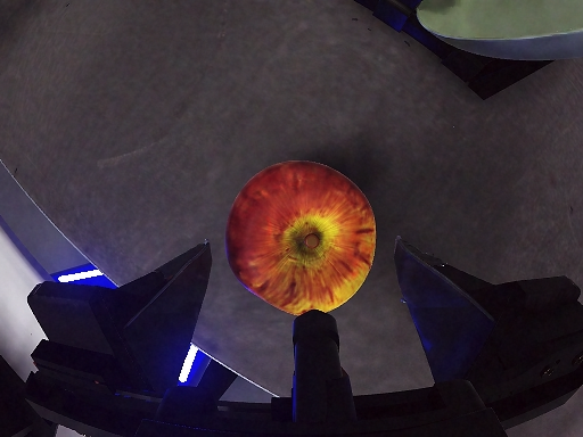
Operator question: how far should I jog the arm left/right and up/down to center on the spot at <21, 16>? In cm, please. A rough figure will do.
Answer: Shift 29 centimetres to the left and 19 centimetres up.
Distance from the jaw tips to the spot at <21, 16> along the approach axis? In cm, please. A rough figure will do.
Answer: 13 centimetres more.
Which direction along each gripper axis, and how far, to get the fingertips on the spot at <106, 8>? In cm, please. A rough figure will do.
Answer: 16 centimetres to the left, 15 centimetres up and 11 centimetres forward from the fingertips.
what's the forward distance to the spot at <203, 145> from the fingertips along the tool axis
In cm, please. A rough figure will do.
Answer: Around 6 centimetres forward.
how much sideways and how much vertical for the gripper to target the spot at <203, 145>
In cm, please. A rough figure will do.
Answer: About 6 centimetres to the left and 4 centimetres up.
